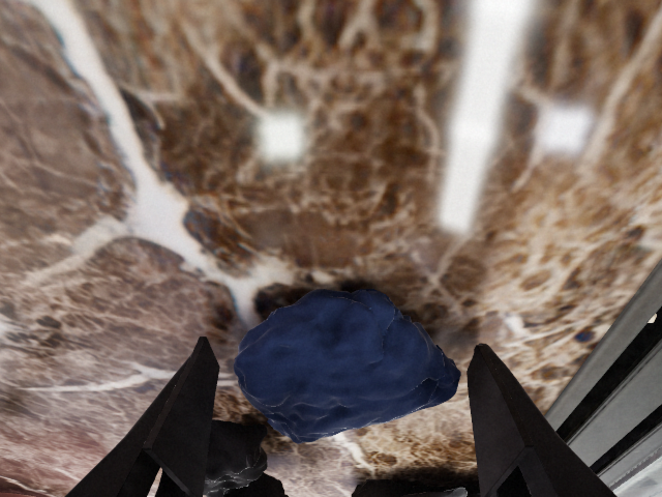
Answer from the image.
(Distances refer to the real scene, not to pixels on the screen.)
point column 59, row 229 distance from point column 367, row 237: 0.07 meters
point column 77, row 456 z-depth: 0.19 meters
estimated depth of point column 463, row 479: 0.21 meters
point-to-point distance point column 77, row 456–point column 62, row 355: 0.09 meters
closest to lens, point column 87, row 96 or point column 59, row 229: Point column 87, row 96
